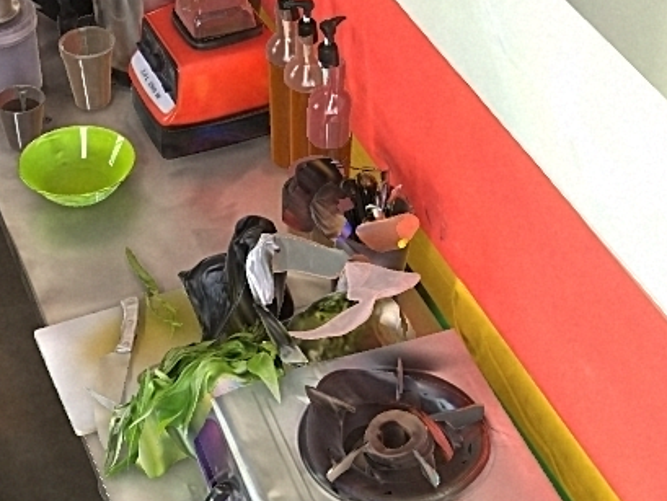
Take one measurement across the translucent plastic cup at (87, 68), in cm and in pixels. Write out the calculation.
Actual size ≈ 13.6 cm
Endpoints: (87, 26), (87, 109)
Size in the image = 109 - 26 = 83 px
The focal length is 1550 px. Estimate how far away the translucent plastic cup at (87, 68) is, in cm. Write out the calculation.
Depth = focal length × actual size / size in the image = 1550 × 13.6 / 83 = 254.0 cm
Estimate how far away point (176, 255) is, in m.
2.274
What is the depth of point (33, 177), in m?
2.375
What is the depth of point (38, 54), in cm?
257.6
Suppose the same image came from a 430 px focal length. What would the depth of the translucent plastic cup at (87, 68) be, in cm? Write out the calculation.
Depth = focal length × actual size / size in the image = 430 × 13.6 / 83 = 70.5 cm
